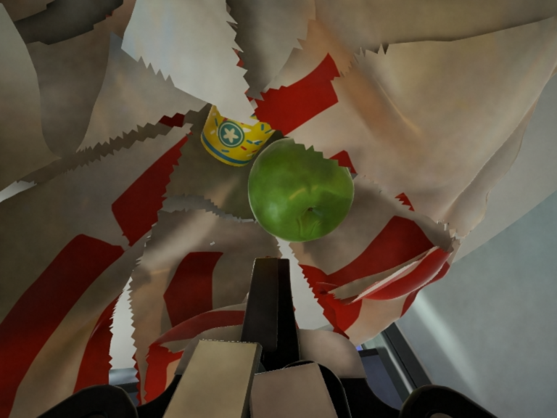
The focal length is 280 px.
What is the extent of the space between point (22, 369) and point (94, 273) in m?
0.047

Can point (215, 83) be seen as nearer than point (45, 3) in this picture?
Yes

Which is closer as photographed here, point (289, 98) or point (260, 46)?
point (260, 46)

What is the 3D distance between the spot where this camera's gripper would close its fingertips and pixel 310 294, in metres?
0.328

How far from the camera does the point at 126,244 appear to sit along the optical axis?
14.5cm

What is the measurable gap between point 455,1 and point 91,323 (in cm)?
22.6

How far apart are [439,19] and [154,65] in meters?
0.106

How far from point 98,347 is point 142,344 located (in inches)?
1.94

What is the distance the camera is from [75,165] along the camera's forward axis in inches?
7.28

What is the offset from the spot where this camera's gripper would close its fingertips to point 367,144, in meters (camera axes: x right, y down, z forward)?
(0.044, -0.054, 0.043)

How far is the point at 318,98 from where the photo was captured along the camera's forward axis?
0.114 metres

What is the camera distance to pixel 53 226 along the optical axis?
0.122 metres

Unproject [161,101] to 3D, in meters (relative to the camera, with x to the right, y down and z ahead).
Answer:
(-0.045, -0.041, 0.107)

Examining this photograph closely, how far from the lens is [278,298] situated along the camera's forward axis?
66 millimetres

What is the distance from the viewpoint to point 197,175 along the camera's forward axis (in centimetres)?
21.4

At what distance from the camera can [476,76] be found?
0.116 meters

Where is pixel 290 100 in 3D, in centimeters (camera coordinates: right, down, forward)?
(0.5, -4.4, 11.2)

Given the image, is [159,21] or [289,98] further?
[289,98]

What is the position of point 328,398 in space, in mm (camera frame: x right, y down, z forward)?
(6, 23, 34)

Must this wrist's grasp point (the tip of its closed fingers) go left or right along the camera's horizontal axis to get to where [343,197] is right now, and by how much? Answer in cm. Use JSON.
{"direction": "right", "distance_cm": 4.5}

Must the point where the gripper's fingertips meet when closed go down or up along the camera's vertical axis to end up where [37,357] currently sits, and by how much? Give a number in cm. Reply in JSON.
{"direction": "down", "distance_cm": 4.6}

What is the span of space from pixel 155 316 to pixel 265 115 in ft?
0.596

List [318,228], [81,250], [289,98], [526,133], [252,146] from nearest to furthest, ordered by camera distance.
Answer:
[289,98] → [81,250] → [252,146] → [318,228] → [526,133]

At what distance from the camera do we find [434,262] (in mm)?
183

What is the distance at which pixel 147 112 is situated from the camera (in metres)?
0.107

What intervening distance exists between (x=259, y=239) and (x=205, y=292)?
0.210 feet

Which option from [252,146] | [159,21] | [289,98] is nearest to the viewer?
[159,21]
